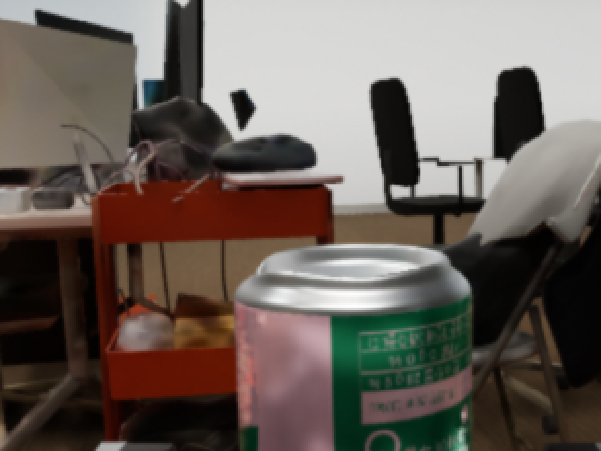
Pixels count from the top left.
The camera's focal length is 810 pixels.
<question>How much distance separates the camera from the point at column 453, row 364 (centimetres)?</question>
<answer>16 cm.</answer>
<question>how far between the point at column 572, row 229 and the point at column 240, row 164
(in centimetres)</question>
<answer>64 cm.</answer>
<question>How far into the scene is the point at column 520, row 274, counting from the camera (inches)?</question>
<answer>62 in.</answer>
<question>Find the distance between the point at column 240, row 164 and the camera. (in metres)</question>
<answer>1.58 m.</answer>
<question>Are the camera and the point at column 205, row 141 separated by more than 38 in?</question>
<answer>Yes.</answer>
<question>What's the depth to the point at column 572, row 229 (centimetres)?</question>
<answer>148 cm.</answer>
